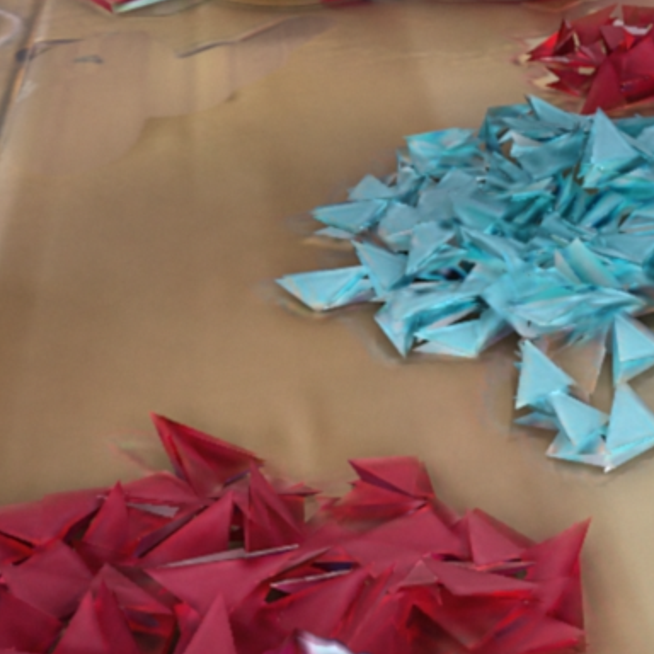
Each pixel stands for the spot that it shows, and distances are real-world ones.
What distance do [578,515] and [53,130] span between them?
0.971 ft

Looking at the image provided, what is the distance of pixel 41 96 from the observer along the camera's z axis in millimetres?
531

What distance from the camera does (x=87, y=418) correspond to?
1.104 ft

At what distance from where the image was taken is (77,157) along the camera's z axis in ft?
1.559

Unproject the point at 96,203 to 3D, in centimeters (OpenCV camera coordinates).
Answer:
(-7.7, -4.1, 44.1)

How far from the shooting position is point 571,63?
1.497 feet

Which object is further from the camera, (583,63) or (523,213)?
(583,63)

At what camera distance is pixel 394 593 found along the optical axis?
0.250 metres

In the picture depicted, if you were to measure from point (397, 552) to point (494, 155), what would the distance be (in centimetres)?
16.9

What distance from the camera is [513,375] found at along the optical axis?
0.324 metres

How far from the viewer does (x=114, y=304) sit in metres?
0.383

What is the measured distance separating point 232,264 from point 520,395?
12.1 centimetres

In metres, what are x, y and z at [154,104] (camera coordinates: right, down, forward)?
(-0.067, -0.086, 0.507)

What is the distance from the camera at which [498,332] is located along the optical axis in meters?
0.335

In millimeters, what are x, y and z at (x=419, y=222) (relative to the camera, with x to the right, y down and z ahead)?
(27, -30, 368)

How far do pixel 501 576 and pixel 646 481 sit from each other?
51 mm

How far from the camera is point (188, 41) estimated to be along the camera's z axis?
1.845 ft

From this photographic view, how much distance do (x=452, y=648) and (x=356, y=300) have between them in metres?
0.136

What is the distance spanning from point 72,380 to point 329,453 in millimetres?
83
